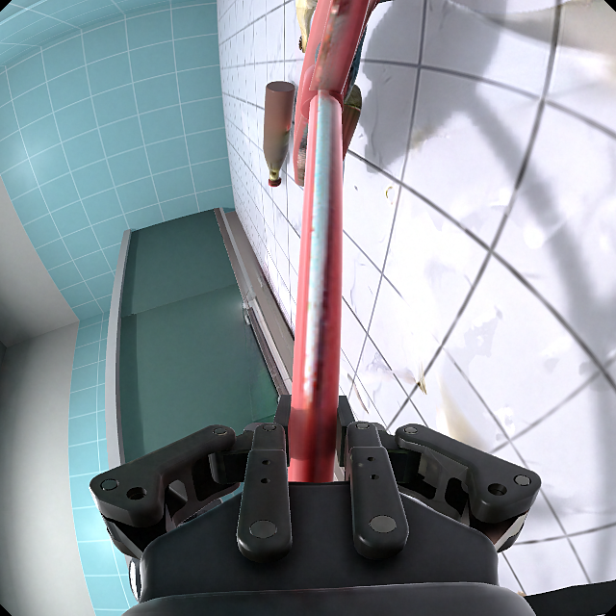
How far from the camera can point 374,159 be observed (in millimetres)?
364

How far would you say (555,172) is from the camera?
14.9 centimetres

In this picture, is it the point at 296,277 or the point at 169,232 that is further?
the point at 169,232

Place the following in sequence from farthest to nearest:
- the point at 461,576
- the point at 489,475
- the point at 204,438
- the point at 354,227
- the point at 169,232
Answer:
the point at 169,232, the point at 354,227, the point at 204,438, the point at 489,475, the point at 461,576

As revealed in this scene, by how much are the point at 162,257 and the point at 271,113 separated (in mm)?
1210

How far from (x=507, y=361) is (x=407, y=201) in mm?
219

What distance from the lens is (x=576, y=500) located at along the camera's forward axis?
0.16 metres

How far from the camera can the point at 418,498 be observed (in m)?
0.09

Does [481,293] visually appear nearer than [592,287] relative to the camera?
No

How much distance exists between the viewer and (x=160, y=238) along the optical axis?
1.62 meters

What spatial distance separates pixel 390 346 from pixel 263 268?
3.534 feet

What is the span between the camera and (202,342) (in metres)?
1.12

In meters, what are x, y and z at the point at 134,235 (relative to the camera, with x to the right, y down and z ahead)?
(-1.138, -0.476, 1.661)

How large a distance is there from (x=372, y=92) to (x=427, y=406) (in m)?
0.46

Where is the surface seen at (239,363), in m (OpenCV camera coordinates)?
(-0.254, 0.204, 1.056)

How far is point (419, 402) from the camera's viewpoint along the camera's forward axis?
0.43m

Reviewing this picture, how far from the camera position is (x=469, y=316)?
290 mm
